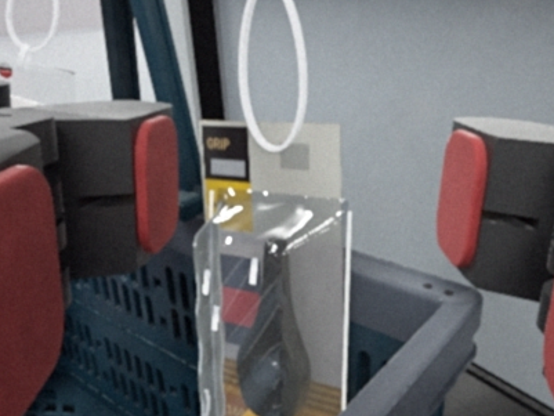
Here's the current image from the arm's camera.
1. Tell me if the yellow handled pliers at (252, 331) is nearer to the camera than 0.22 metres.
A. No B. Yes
B. Yes
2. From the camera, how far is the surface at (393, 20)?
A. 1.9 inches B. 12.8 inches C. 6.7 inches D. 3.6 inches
B. 12.8 inches
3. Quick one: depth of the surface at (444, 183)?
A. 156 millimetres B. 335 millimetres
A. 156 millimetres
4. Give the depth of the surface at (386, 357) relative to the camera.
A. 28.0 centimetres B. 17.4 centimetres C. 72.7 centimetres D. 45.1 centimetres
B. 17.4 centimetres
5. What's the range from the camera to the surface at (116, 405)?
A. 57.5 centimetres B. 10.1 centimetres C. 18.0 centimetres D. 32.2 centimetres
D. 32.2 centimetres
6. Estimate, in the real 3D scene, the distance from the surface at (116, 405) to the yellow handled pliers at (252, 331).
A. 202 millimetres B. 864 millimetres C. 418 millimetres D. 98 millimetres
A. 202 millimetres
